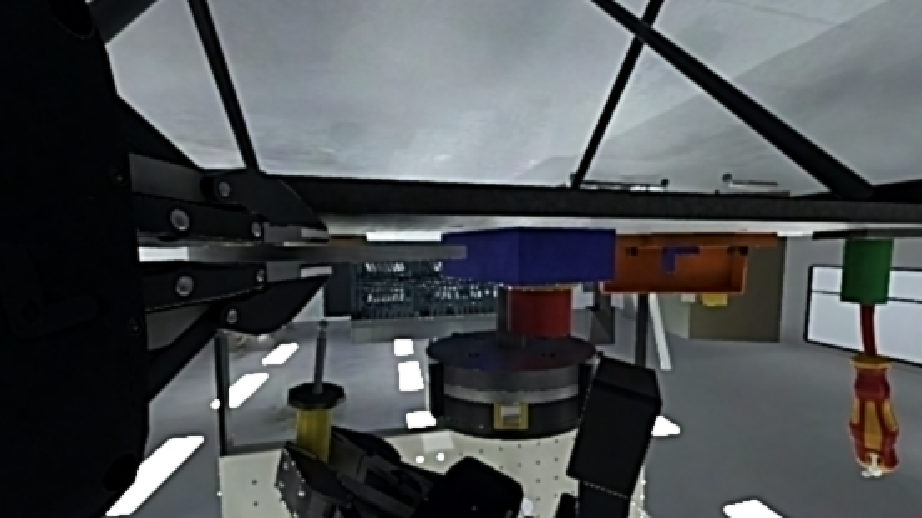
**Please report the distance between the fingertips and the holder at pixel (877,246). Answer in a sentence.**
The gap between the jaw tips and the holder is about 42.1 centimetres.

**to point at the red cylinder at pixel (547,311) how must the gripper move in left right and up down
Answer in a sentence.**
To center the red cylinder on the tool axis, the gripper moves 10.4 centimetres to the right and 4.5 centimetres down.

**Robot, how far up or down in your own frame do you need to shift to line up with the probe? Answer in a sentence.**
To bring the jaws onto the probe vertically in the wrist view, the gripper should travel 8.8 centimetres down.

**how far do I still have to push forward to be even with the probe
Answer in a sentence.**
Along the tool axis, the probe sits beyond the tool tip by 5.4 centimetres.

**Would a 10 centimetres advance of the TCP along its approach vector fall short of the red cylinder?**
Yes.

